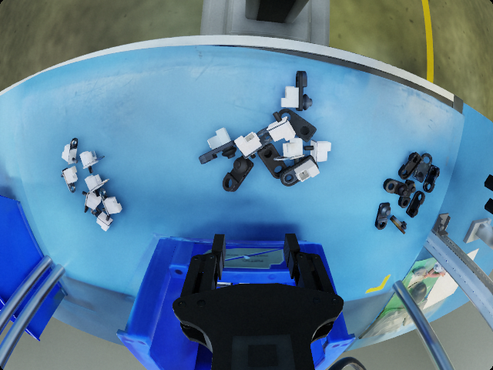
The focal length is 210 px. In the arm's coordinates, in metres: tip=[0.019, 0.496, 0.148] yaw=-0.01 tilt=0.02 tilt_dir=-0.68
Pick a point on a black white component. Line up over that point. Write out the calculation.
Black white component: pixel (294, 95)
Going straight down, the gripper lands at: (250, 186)
Offset right in the picture ≈ 0.047 m
Offset up in the picture ≈ 0.113 m
Picture right, in the arm's axes = (cos(yaw), sin(yaw)) = (cos(-0.01), sin(-0.01)) = (1.000, -0.010)
Picture up, in the arm's axes = (-sin(yaw), cos(yaw)) = (0.010, 1.000)
Move = offset right · picture right + offset up · picture up = 0.047 · (1.000, -0.010) + 0.113 · (0.010, 1.000) = (0.048, 0.113) m
Goal = tip + move = (0.019, 0.496) + (0.048, 0.113) = (0.067, 0.609) m
Length of the move = √(0.048² + 0.113²) = 0.123 m
Lined up already (within 0.02 m)? 0.123 ≥ 0.02, so no
